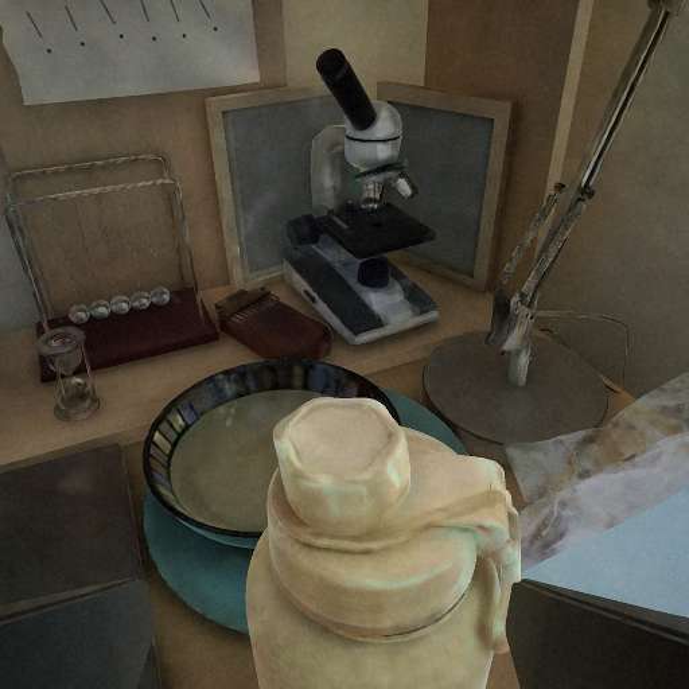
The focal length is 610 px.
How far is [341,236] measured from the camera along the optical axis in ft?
2.039

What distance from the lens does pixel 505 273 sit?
513 millimetres

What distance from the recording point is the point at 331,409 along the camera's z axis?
190 mm

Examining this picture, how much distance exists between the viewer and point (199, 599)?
410mm

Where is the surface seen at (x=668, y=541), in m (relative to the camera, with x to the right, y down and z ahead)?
(0.221, 0.135, 0.414)

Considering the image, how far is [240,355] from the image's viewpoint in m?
0.644

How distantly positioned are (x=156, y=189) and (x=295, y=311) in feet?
0.687

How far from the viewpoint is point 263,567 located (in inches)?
8.15

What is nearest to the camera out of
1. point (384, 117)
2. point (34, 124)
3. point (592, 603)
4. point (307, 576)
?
point (592, 603)

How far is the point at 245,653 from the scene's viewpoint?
0.393 m

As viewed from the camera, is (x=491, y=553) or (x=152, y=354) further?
(x=152, y=354)

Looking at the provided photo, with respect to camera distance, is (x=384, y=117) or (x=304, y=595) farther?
(x=384, y=117)

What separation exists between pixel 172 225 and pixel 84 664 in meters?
0.654

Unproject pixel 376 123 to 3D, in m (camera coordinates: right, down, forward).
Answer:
(0.029, -0.205, 0.562)

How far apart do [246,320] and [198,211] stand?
0.158 meters

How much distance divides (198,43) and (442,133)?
11.11 inches

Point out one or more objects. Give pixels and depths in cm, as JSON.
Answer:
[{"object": "small glass hourglass", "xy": [67, 351], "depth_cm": 52.3}, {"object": "desk lamp", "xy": [563, 394], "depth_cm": 56.6}, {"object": "wooden kalimba", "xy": [250, 311], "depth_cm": 68.2}]

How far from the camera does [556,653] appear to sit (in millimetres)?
78
